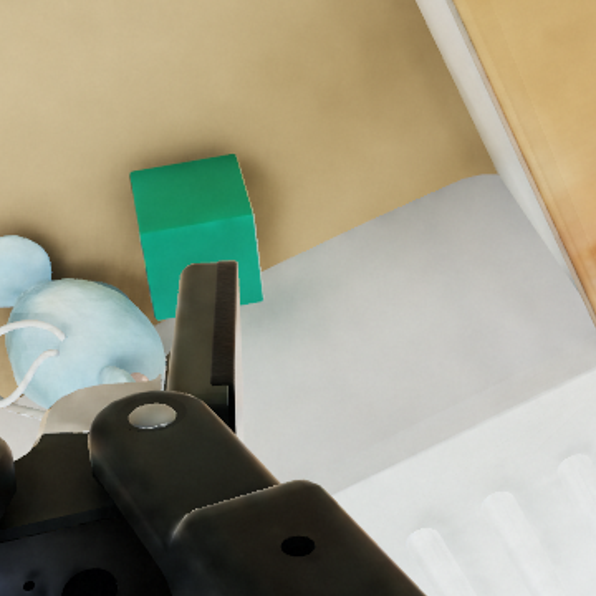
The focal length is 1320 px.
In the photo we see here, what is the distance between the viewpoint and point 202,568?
0.095 metres

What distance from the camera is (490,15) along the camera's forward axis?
23.5cm

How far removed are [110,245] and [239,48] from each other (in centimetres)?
6.8

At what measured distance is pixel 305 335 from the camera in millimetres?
339

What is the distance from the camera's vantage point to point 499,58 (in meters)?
0.239

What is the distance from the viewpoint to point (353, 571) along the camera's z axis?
0.298 feet

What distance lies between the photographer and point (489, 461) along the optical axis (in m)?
0.285

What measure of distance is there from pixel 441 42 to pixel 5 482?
0.723 ft

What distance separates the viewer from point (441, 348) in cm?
30.7

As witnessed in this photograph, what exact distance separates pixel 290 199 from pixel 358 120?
0.030m

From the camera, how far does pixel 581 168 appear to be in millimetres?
252

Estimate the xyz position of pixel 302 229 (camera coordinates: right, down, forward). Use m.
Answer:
(0.001, -0.019, 0.369)

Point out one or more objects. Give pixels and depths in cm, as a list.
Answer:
- light blue toy (86, 333): 33.6 cm

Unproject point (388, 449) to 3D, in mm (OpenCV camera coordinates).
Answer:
(19, 33, 287)

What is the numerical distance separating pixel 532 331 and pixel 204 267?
153 millimetres
